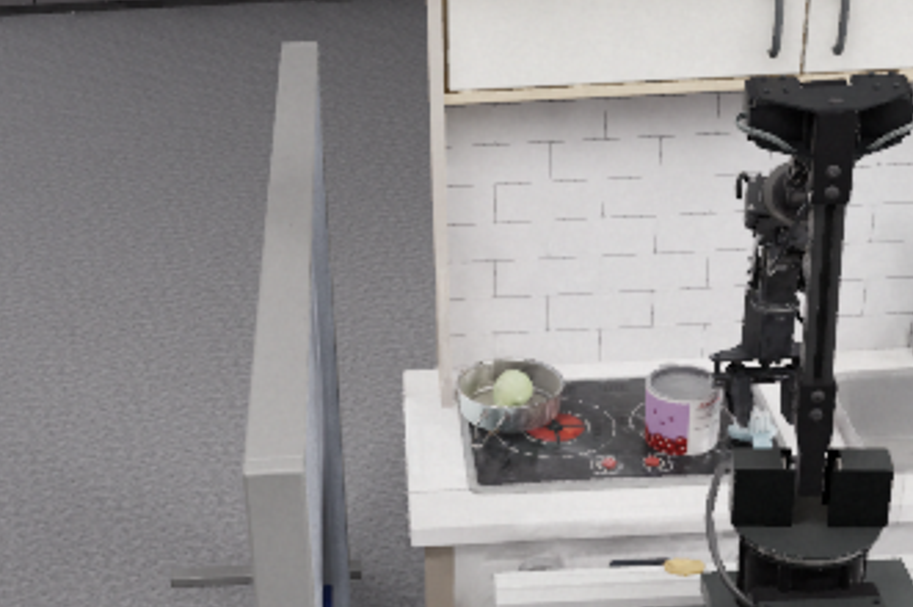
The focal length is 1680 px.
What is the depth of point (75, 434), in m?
2.866
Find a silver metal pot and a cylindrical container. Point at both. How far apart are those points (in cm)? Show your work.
Silver metal pot: pixel (470, 390), depth ≈ 155.4 cm
Cylindrical container: pixel (699, 431), depth ≈ 143.9 cm
Offset in the image plane ≈ 19.4 cm
Depth offset = 155.4 - 143.9 = 11.5 cm
Straight-line distance = √(offset in the image plane² + depth offset²) = √(19.4² + 11.5²) = 22.6 cm
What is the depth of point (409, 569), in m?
2.471
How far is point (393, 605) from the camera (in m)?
2.395
